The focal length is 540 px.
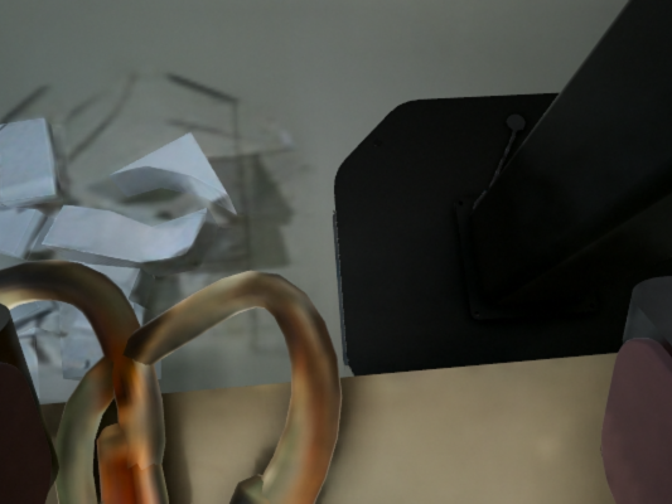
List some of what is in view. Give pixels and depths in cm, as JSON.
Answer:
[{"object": "dull orange scissors", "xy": [309, 335], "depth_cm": 11.0}]

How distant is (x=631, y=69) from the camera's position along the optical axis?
37.0 centimetres

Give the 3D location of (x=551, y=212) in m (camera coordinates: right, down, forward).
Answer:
(0.202, -0.037, 0.507)

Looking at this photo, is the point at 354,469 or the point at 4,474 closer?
the point at 4,474

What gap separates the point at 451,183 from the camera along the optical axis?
802 mm

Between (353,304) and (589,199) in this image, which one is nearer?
(589,199)

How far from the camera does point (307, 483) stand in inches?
4.03

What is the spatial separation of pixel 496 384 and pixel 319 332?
40 millimetres

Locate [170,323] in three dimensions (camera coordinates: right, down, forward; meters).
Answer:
(-0.033, 0.014, 0.111)

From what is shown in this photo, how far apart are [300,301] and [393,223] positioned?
67.7cm

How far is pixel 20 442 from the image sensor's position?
0.087 m

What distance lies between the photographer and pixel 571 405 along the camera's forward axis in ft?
0.382

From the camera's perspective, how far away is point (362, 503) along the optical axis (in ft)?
0.362

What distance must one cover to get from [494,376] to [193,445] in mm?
65

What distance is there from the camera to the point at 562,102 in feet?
1.546

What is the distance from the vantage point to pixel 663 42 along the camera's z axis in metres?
0.335

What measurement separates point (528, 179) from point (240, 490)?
0.515m

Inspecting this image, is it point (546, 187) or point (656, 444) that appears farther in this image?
point (546, 187)
